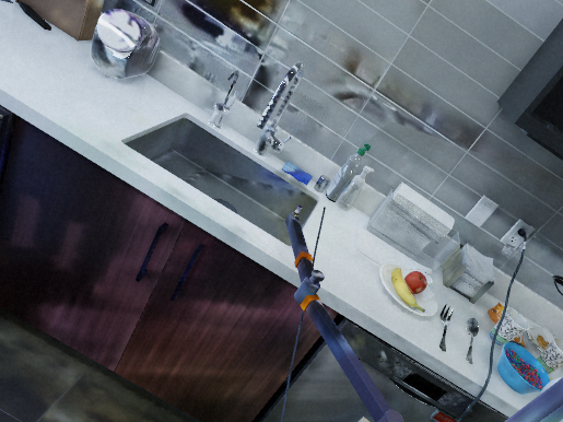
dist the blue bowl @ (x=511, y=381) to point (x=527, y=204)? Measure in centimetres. 65
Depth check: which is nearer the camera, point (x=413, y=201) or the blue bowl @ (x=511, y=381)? blue bowl @ (x=511, y=381)
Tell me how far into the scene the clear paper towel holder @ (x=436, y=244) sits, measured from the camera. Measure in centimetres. 157
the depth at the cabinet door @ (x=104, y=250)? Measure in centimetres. 140
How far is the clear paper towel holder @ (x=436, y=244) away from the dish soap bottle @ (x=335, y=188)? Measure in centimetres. 42
